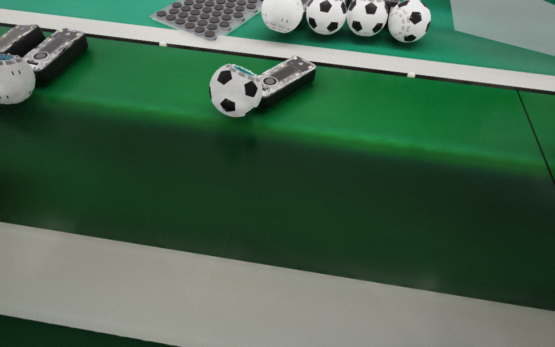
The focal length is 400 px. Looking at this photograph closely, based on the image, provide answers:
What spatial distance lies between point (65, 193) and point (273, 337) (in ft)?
0.893

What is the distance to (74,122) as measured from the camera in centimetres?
50.6

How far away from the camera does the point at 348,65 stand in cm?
61.1

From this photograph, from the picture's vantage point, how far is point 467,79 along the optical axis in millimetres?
601

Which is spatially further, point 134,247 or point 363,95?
point 363,95

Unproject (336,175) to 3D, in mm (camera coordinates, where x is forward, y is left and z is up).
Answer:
(465, -69, -3)

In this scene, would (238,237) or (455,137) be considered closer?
(238,237)

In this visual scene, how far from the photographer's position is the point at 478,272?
0.390 m

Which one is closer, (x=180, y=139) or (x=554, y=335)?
(x=554, y=335)

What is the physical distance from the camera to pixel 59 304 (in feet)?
1.146

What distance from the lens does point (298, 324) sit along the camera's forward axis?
0.347 metres

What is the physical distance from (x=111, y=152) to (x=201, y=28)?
283 millimetres

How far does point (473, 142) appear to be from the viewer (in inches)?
20.18

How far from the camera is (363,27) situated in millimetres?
633

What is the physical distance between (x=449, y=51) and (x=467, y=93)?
110 millimetres

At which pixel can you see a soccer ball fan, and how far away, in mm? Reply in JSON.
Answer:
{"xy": [226, 87], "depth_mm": 463}

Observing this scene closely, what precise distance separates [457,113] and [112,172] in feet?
1.497

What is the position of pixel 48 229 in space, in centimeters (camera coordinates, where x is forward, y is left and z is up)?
(40.1, 23.1, -5.7)
